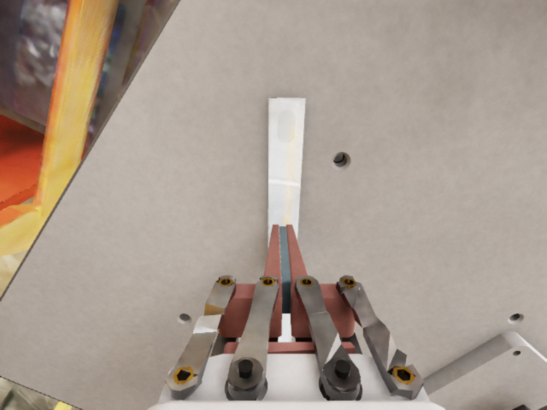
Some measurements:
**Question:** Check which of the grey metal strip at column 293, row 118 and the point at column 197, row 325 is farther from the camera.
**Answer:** the grey metal strip at column 293, row 118

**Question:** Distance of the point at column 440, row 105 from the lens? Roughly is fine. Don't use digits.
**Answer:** seven inches

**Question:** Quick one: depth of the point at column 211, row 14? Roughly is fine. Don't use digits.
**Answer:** six inches

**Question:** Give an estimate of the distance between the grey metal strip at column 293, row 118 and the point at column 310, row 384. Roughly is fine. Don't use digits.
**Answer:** five inches

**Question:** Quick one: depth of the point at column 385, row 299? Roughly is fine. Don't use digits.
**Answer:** ten inches

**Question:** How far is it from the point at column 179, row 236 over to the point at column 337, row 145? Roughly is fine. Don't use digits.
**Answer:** five inches

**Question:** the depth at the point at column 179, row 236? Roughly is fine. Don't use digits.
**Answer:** nine inches

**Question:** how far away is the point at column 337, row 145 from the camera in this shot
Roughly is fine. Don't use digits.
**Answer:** eight inches

